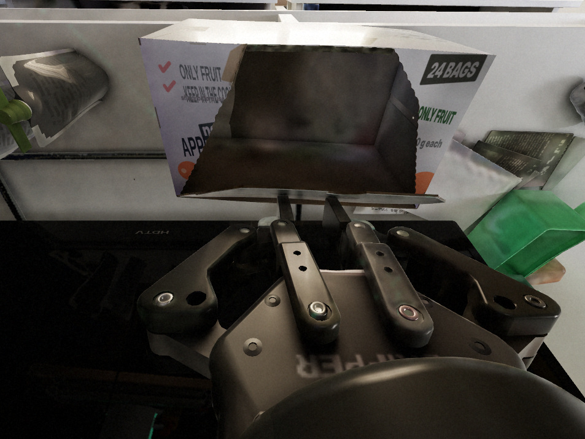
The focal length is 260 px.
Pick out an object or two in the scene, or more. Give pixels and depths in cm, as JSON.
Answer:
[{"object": "green plastic bin", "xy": [544, 229], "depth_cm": 38.4}, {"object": "dark printed rectangle", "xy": [507, 157], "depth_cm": 39.3}, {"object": "cardboard box", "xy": [364, 132], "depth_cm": 35.6}]

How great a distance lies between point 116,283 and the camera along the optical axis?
32.1cm

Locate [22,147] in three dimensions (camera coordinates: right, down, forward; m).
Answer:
(-0.235, -0.063, 0.200)

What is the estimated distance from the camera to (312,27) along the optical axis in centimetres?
21.2

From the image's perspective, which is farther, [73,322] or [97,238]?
[97,238]

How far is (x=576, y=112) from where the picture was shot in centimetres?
36.5

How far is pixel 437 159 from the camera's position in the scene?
23.5 cm

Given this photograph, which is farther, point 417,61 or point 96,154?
point 96,154

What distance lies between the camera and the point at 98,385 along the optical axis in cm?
25.0

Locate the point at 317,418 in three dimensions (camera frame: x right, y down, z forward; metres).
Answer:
(0.003, 0.028, 0.040)

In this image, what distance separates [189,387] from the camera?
0.256 metres

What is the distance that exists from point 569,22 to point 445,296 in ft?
2.059

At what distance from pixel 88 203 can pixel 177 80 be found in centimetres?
35.6

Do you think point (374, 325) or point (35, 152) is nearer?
point (374, 325)

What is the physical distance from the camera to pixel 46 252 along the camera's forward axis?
1.128ft

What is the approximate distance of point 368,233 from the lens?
12.5 cm

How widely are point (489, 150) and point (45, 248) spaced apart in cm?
64.3

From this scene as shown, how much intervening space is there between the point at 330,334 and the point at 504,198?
0.495 m
